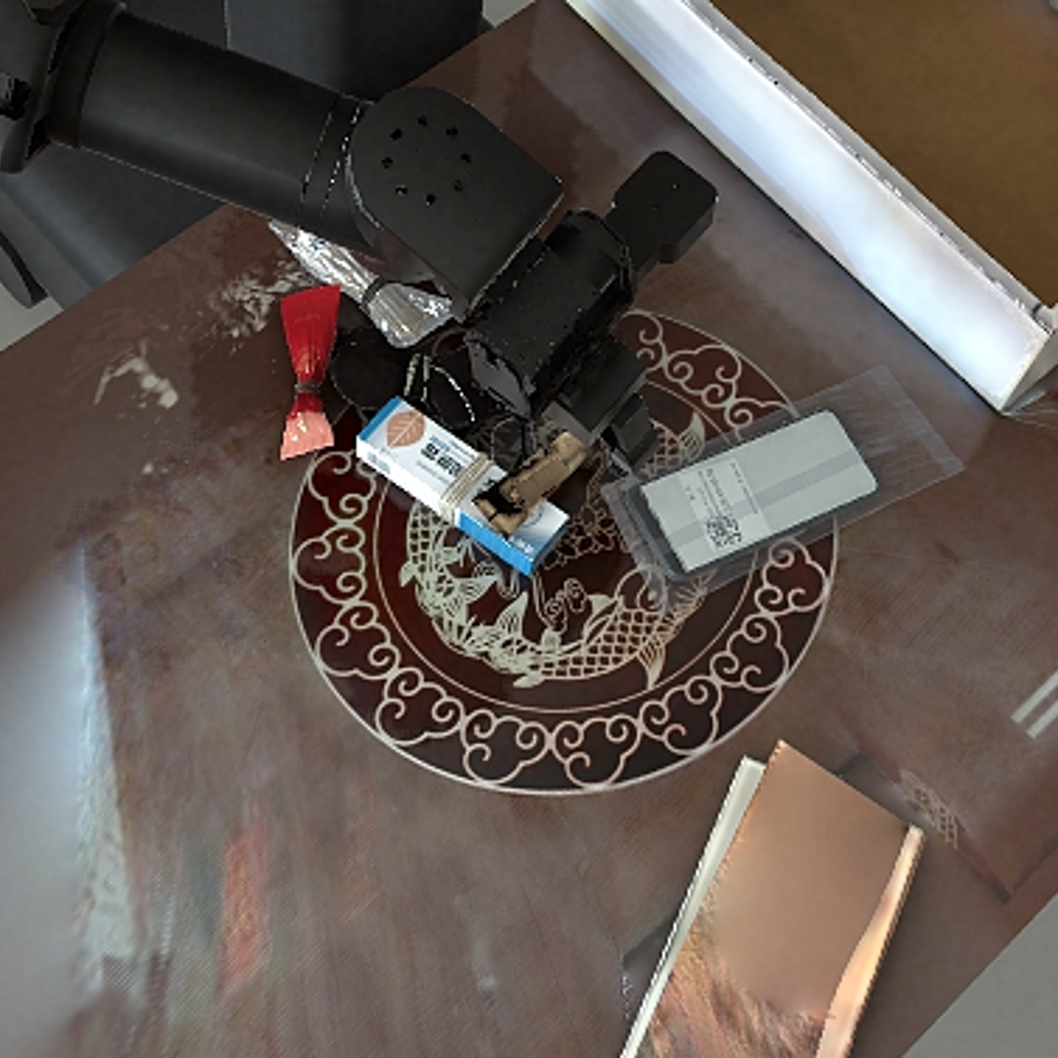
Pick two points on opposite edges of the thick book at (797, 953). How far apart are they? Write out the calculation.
True size ≈ 12.3 cm
Endpoints: (682, 907), (872, 984)
Size in pixels = sqrt((872 - 682)^2 + (984 - 907)^2) = 205 px
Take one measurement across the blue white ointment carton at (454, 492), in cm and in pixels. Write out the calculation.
True size ≈ 5.1 cm
Endpoints: (438, 515), (483, 454)
Size in pixels = sqrt((483 - 438)^2 + (515 - 454)^2) = 76 px
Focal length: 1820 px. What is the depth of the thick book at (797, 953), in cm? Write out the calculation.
Depth = focal length * true size / size in pixels = 1820 * 12.3 / 205 = 109.2 cm
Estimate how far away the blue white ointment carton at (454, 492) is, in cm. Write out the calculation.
Depth = focal length * true size / size in pixels = 1820 * 5.1 / 76 = 122.1 cm
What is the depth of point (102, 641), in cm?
116.3
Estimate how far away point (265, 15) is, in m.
1.37
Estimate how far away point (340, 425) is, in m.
1.25
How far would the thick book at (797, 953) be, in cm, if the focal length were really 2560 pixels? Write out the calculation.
Depth = focal length * true size / size in pixels = 2560 * 12.3 / 205 = 153.6 cm
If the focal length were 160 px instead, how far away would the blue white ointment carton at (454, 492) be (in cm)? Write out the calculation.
Depth = focal length * true size / size in pixels = 160 * 5.1 / 76 = 10.7 cm
